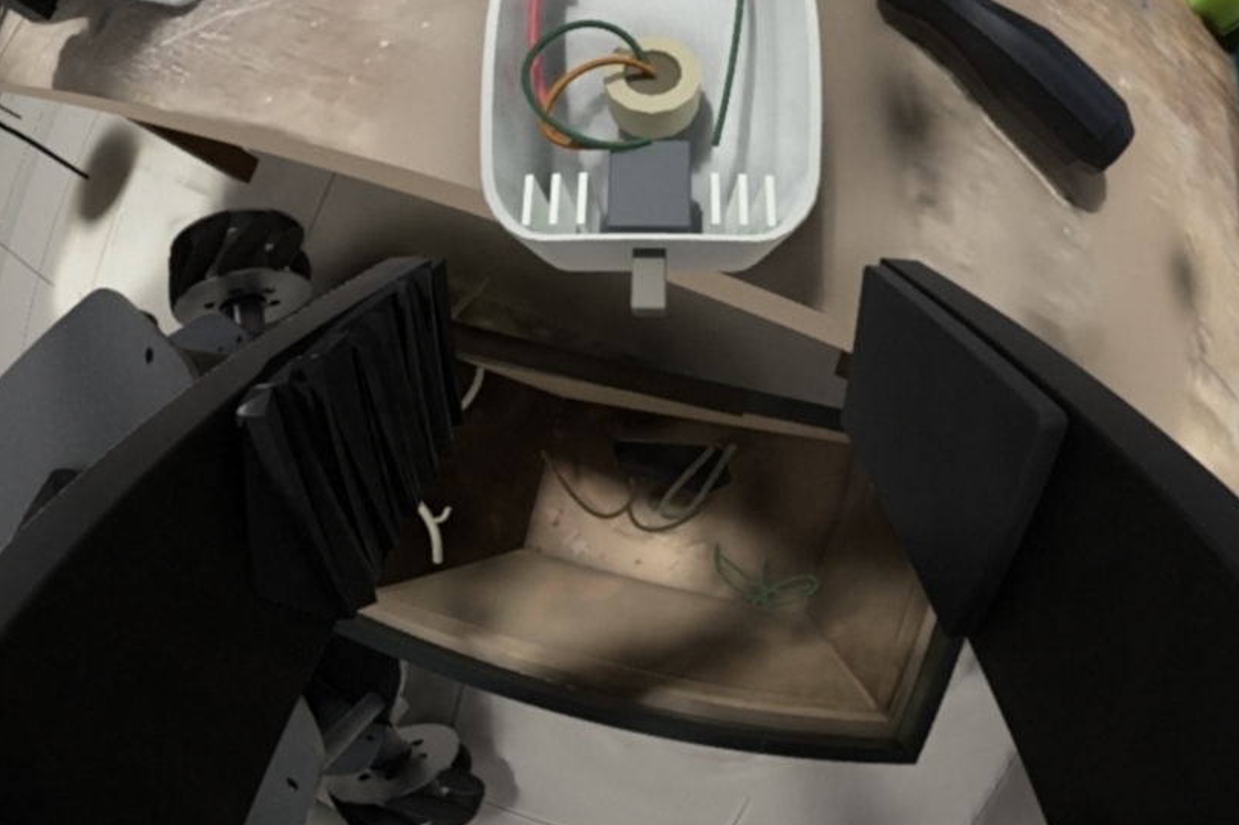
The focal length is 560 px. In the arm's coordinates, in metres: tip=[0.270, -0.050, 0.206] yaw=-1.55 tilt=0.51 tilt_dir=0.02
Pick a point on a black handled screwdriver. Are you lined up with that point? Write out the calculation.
Black handled screwdriver: at (1023, 66)
Where the gripper would land: (658, 390)
Offset right in the picture ≈ 0.075 m
Offset up in the picture ≈ 0.059 m
Picture right, in the arm's axes = (cos(yaw), sin(yaw)) = (cos(-1.55), sin(-1.55)) = (0.021, -1.000)
Picture up, in the arm's axes = (-sin(yaw), cos(yaw)) = (1.000, 0.021)
Move = offset right × picture right + offset up × picture up = 0.075 × (0.021, -1.000) + 0.059 × (1.000, 0.021) = (0.061, -0.074) m
Target = tip + move = (0.270, -0.050) + (0.061, -0.074) = (0.331, -0.124) m
Length of the move = √(0.061² + (-0.074)²) = 0.096 m
Lined up (within 0.02 m)? 0.096 ≥ 0.02, so no
